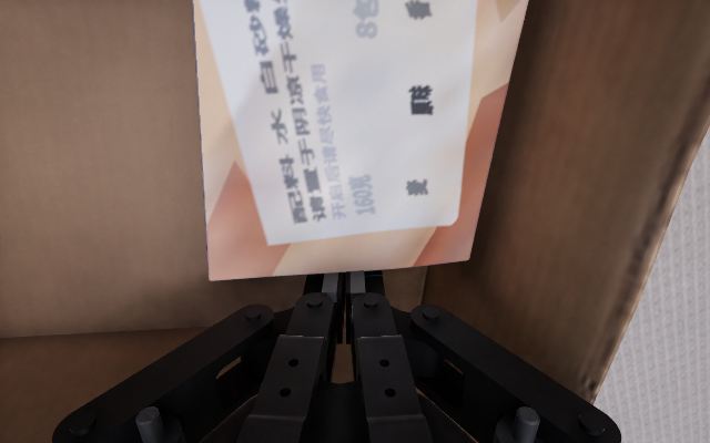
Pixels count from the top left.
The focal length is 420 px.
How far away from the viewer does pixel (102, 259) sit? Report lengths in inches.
7.6
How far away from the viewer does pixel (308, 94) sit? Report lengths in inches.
4.8
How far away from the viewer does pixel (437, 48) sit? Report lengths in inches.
4.9
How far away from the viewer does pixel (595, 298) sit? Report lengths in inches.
4.4
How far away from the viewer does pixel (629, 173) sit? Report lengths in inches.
4.0
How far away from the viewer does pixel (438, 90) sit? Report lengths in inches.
5.1
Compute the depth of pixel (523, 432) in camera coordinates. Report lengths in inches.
3.7
